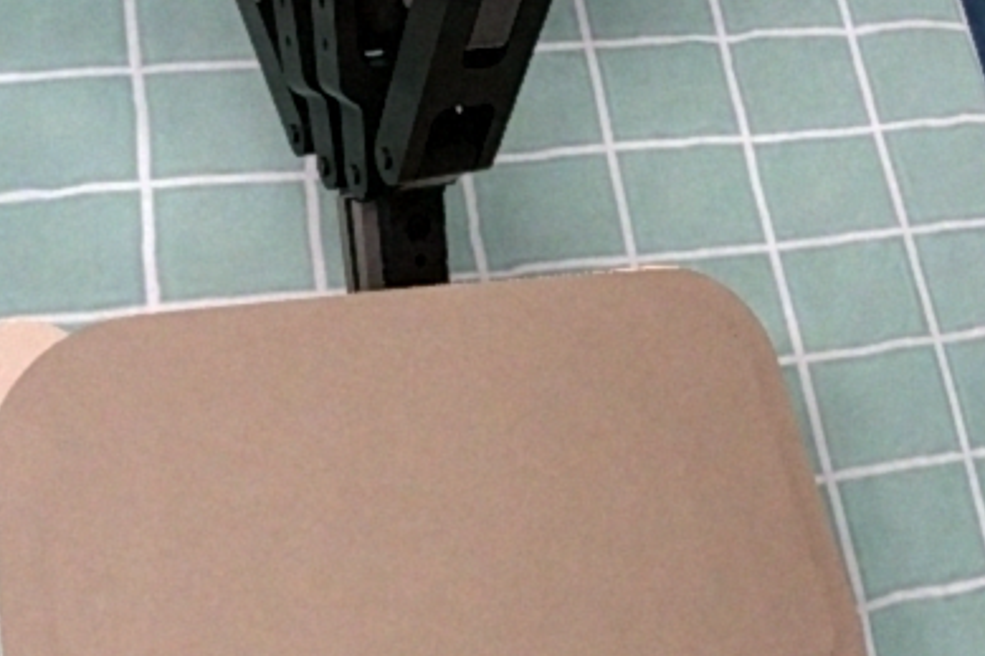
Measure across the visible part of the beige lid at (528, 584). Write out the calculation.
Actual size: about 18.5 cm
Edges: (0, 647), (837, 548)
Size in the image = sqrt((837 - 0)^2 + (647 - 548)^2) = 843 px
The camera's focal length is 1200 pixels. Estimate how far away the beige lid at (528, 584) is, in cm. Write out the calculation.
Depth = focal length * actual size / size in the image = 1200 * 18.5 / 843 = 26.3 cm
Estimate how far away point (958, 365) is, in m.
0.390
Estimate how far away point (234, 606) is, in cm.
23.8
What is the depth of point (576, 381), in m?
0.286
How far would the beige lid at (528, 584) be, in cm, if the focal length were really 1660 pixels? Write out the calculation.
Depth = focal length * actual size / size in the image = 1660 * 18.5 / 843 = 36.4 cm
